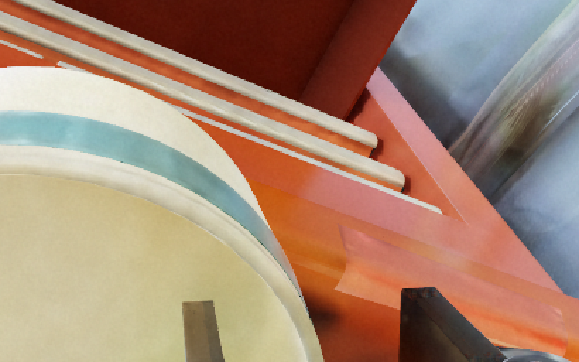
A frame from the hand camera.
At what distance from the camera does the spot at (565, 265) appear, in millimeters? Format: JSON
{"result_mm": 478}
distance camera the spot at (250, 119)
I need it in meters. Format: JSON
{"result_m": 0.345}
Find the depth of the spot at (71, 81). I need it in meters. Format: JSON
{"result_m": 0.155}
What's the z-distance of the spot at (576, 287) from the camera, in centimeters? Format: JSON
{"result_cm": 46.4}
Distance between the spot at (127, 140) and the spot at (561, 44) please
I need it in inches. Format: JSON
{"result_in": 19.2}
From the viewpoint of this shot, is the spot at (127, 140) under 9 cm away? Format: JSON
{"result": false}
